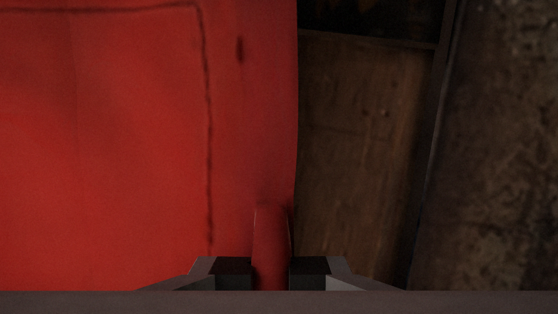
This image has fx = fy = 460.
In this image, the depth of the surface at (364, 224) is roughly 17.5 centimeters.
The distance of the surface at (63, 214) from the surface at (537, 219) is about 15.5 centimeters.
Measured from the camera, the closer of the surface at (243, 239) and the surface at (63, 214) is the surface at (243, 239).
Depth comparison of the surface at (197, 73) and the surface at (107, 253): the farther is the surface at (107, 253).
